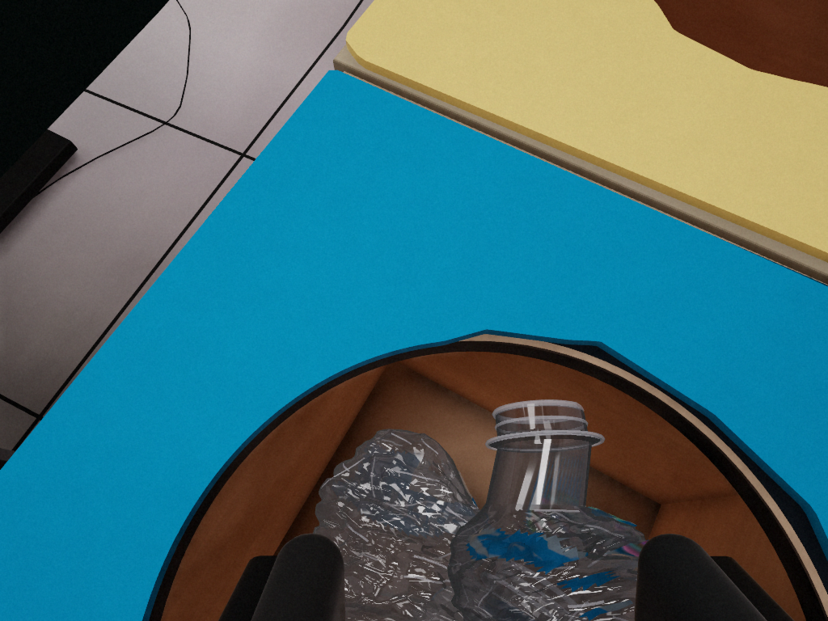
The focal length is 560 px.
1. how should u move the fingers to reach the surface at (335, 146) (side, height, depth)
Measure in millimeters.
23 millimeters left; 63 millimeters up; 16 millimeters forward.
2. how should u move the fingers to reach the surface at (601, 57) (side, height, depth)
Measure in millimeters.
21 millimeters right; 79 millimeters up; 26 millimeters forward.
3. how should u move the fingers to reach the surface at (364, 148) (side, height, depth)
Measure in millimeters.
19 millimeters left; 63 millimeters up; 16 millimeters forward.
